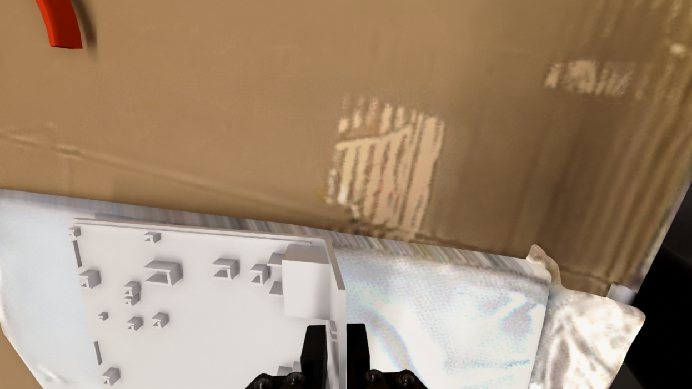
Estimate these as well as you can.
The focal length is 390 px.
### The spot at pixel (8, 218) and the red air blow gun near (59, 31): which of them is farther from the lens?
The spot at pixel (8, 218) is further.

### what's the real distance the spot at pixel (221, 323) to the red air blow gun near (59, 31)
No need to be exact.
15 centimeters or so.

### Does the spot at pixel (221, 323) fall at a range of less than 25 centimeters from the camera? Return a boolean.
True

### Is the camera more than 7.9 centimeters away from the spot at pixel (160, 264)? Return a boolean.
True

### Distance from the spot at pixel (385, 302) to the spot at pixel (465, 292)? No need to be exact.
They're about 4 centimeters apart.

